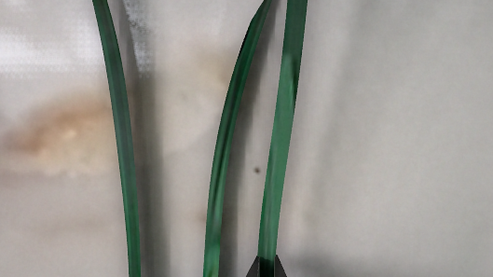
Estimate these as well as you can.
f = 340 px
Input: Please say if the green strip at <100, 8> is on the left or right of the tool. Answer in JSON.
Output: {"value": "left"}
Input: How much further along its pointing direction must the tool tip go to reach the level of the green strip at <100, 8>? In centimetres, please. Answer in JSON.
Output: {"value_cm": 4.0}
